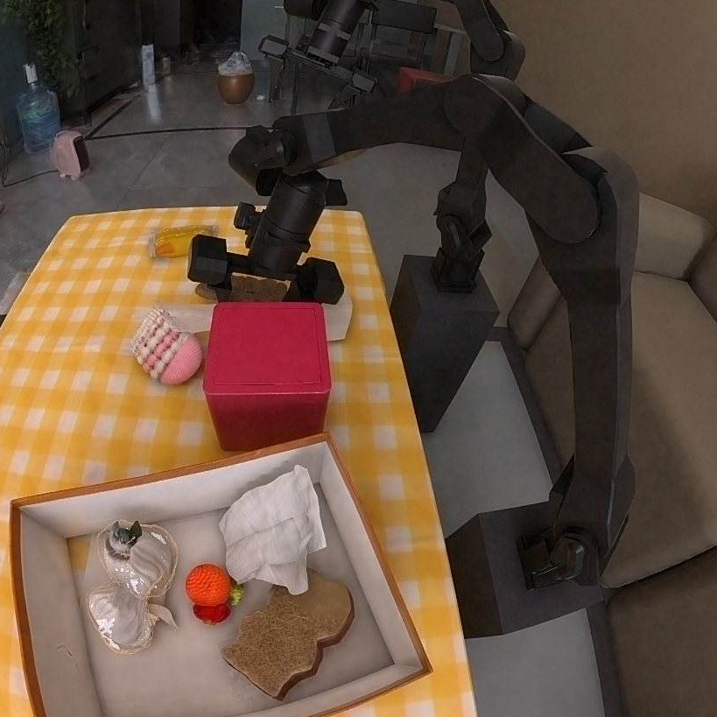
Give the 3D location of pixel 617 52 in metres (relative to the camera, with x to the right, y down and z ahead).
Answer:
(1.115, -1.270, 1.115)

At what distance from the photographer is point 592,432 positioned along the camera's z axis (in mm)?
251

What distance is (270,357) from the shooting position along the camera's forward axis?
0.368m

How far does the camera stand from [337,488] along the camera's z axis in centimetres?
34.1

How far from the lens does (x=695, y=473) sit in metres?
0.510

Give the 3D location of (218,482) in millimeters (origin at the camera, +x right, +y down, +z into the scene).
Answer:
(-121, 109, 327)

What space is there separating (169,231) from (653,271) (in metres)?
1.185

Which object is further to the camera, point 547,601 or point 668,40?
point 668,40

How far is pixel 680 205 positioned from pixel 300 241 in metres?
1.393

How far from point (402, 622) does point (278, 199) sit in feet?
1.277

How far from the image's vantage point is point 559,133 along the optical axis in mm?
215

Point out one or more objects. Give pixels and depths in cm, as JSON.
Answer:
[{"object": "brown sponge", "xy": [270, 643], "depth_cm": 26.6}, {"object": "white crinkled cloth", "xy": [279, 524], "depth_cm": 32.0}]

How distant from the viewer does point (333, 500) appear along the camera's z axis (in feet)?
1.217

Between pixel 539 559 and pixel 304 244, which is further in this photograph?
pixel 304 244

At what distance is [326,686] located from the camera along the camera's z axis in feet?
0.912

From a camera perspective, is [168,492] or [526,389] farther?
[526,389]

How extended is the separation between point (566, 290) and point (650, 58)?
167.2 cm

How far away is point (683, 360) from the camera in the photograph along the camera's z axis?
0.664 m
